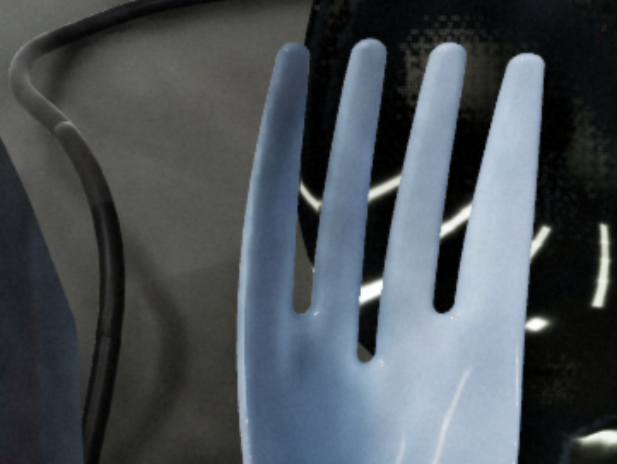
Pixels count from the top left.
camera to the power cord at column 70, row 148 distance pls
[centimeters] About 40 cm.
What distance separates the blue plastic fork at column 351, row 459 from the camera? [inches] About 6 in.
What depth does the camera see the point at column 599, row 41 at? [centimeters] About 16 cm.
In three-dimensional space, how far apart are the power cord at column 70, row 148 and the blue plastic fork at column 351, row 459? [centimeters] About 26 cm.
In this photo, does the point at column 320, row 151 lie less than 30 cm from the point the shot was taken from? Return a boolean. True
